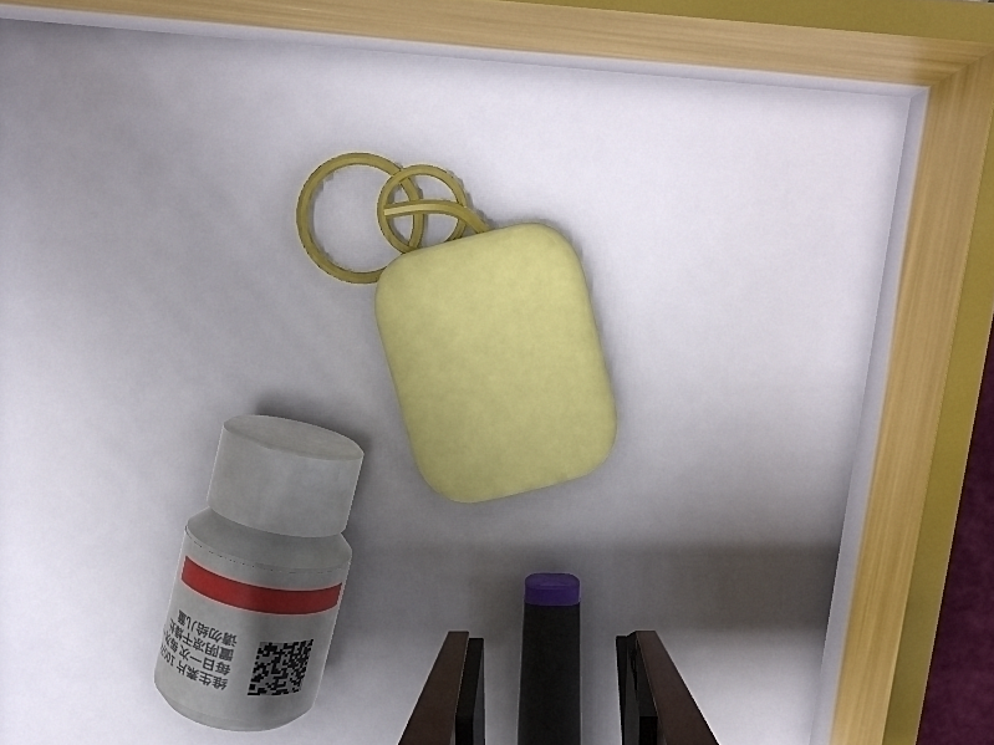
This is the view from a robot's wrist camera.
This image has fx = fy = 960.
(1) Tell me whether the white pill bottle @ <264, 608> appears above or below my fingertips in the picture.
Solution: above
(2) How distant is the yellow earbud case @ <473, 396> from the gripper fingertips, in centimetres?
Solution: 6.3 cm
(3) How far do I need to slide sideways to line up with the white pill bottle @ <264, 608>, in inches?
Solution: left: 2.3 in
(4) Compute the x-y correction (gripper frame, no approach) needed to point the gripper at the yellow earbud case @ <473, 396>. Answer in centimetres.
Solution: left: 1.6 cm; up: 5.9 cm
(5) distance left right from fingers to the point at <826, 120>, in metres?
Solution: right: 0.062 m
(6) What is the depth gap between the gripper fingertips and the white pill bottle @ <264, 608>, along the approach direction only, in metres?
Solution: 0.006 m
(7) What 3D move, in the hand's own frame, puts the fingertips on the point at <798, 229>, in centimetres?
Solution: right: 5.7 cm; up: 9.4 cm; forward: 4.3 cm
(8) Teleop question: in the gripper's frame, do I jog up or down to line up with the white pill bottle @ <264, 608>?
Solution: up
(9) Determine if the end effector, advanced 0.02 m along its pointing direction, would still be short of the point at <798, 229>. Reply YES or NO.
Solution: YES
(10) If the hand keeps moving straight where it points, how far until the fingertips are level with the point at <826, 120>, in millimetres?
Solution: 43 mm
